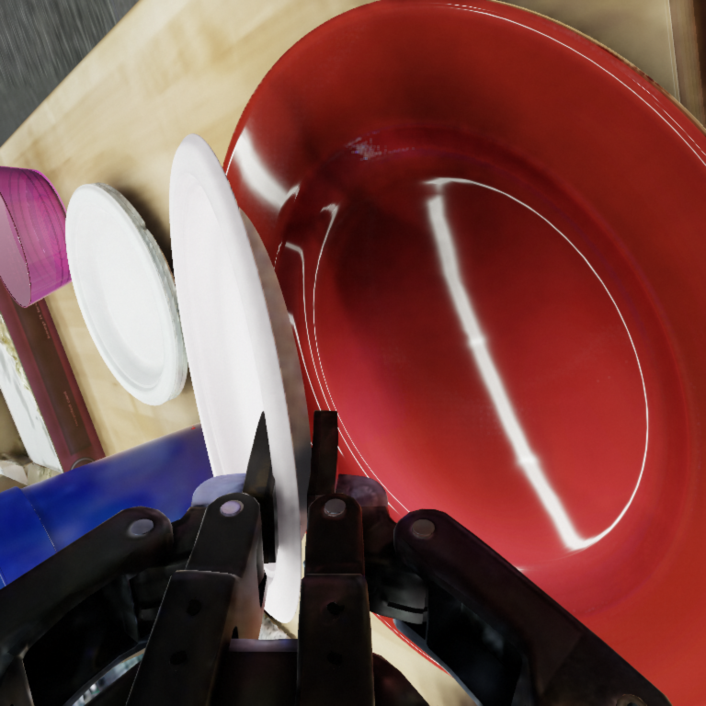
(1) Tell me the distance between the camera and the white plate seen at <222, 347>.
A. 1430 mm
B. 812 mm
C. 262 mm
D. 461 mm
Solution: C
(2) Pixel <103, 349> or pixel <142, 582>, farther from camera?
A. pixel <142, 582>
B. pixel <103, 349>
Solution: B
(3) Depth check: which is nearer the camera, pixel <531, 395> or pixel <639, 255>?
A. pixel <531, 395>
B. pixel <639, 255>
Solution: B
